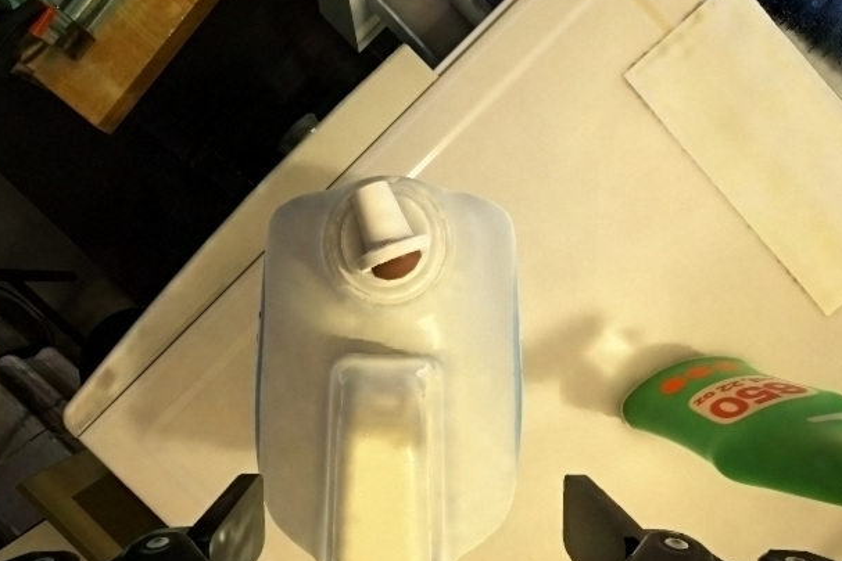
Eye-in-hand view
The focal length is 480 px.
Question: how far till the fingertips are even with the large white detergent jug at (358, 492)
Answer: 0.031 metres

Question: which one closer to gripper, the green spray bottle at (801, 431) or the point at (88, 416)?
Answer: the green spray bottle at (801, 431)

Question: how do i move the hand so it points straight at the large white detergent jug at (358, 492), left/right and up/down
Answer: left: 0.020 metres / down: 0.015 metres

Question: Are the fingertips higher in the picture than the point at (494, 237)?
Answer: no

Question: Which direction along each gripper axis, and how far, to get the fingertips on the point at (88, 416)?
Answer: left: 0.290 metres / down: 0.055 metres / forward: 0.288 metres

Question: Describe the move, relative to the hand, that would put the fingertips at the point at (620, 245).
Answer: right: 0.193 metres / up: 0.100 metres / forward: 0.290 metres

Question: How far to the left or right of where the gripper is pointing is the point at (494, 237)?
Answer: right: 0.048 metres

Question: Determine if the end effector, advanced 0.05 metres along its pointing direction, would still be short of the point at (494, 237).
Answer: yes

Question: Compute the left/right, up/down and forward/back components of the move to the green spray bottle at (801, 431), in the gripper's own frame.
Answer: right: 0.239 metres / down: 0.025 metres / forward: 0.143 metres

